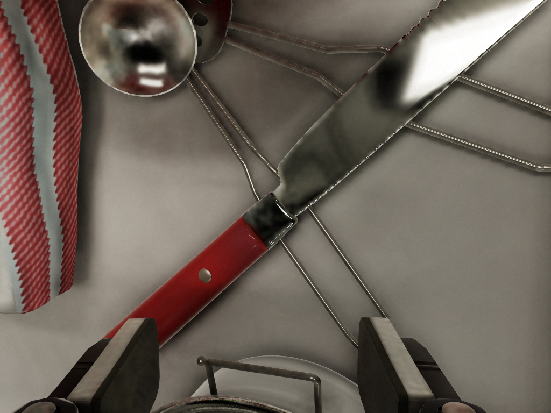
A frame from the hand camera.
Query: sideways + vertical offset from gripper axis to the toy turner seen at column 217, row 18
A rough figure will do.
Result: 0.01 metres to the left and 0.09 metres up in the gripper's own frame.
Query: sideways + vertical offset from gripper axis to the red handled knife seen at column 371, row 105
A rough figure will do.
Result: 0.03 metres to the right and 0.06 metres up in the gripper's own frame.
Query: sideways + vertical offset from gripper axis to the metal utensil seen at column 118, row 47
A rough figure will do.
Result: 0.04 metres to the left and 0.08 metres up in the gripper's own frame.
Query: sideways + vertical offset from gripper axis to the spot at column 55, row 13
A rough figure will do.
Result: 0.06 metres to the left and 0.09 metres up in the gripper's own frame.
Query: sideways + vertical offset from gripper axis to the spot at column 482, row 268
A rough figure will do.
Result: 0.06 metres to the right and 0.02 metres up in the gripper's own frame.
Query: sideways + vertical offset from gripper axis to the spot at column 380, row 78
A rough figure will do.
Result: 0.03 metres to the right and 0.07 metres up in the gripper's own frame.
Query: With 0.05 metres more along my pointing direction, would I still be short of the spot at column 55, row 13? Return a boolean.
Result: False
